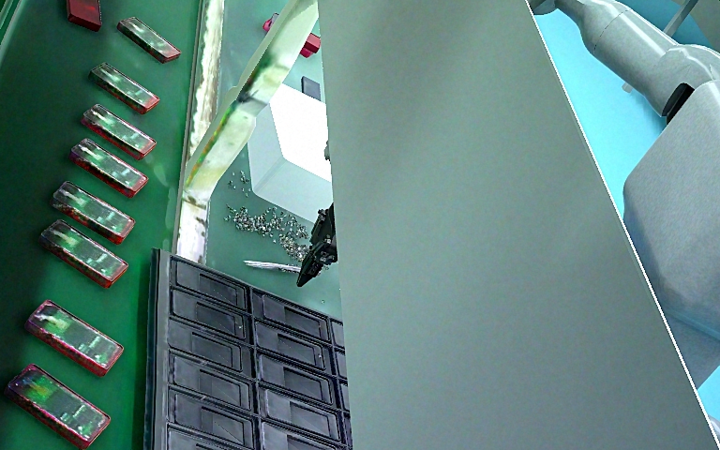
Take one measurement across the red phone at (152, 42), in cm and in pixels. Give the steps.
Physical size ≈ 12.4 cm
Opposite edges: (122, 19), (174, 59)
Size in pixels = √((174 - 122)² + (59 - 19)²) = 66 px
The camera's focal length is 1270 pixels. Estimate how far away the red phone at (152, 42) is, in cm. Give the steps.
Depth = focal length · physical size / size in pixels = 1270 · 12.4 / 66 = 238.6 cm
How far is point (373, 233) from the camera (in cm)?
118.6
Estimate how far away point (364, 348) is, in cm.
108.9
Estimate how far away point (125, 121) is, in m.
2.083
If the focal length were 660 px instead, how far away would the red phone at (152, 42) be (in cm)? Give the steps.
Depth = focal length · physical size / size in pixels = 660 · 12.4 / 66 = 124.0 cm
